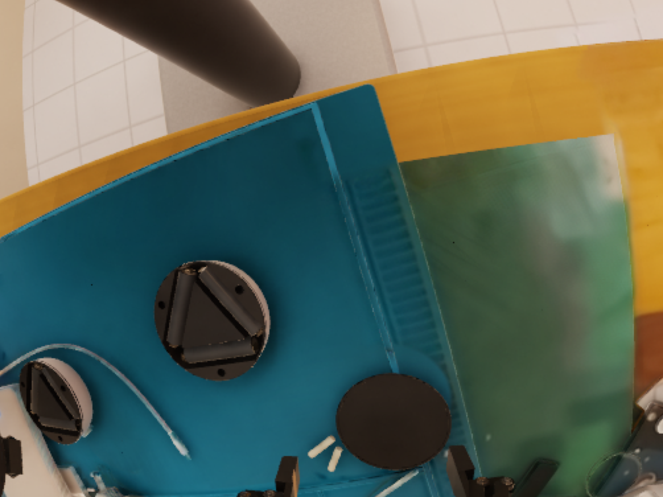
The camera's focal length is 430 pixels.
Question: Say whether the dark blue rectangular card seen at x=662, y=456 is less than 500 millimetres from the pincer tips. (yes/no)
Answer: yes

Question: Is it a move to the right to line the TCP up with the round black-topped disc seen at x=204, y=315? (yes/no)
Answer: no

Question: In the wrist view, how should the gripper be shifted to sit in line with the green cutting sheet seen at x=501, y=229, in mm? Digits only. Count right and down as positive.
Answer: [70, -104]

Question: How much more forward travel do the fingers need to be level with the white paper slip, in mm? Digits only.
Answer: 35

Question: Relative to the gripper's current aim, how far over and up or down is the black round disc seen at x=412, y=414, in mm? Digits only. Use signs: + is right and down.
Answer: [24, 0]

